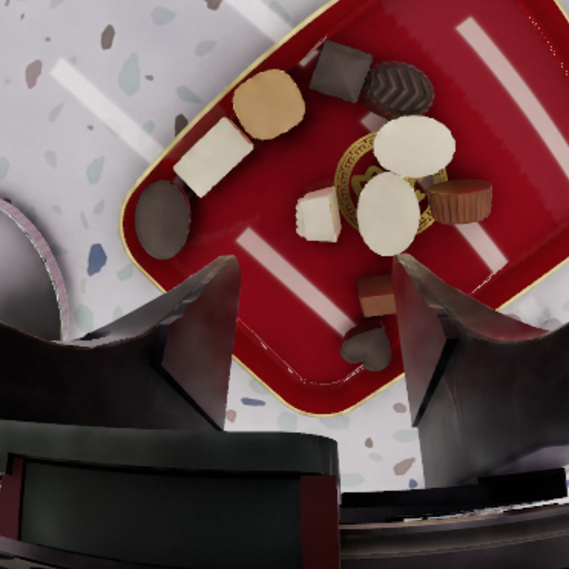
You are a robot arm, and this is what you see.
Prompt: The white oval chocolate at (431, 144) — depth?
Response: around 0.178 m

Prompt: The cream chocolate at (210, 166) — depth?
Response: around 0.199 m

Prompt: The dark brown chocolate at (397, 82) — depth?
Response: around 0.172 m

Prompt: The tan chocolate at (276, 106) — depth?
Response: around 0.177 m

